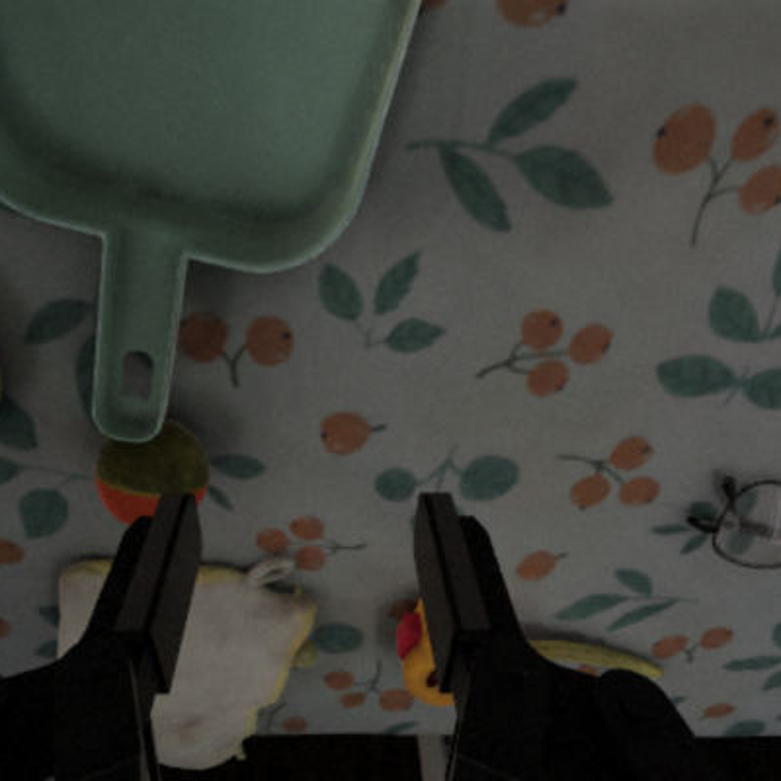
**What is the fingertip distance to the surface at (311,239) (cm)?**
10.3 centimeters

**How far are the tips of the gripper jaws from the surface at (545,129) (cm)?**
16.0 centimeters

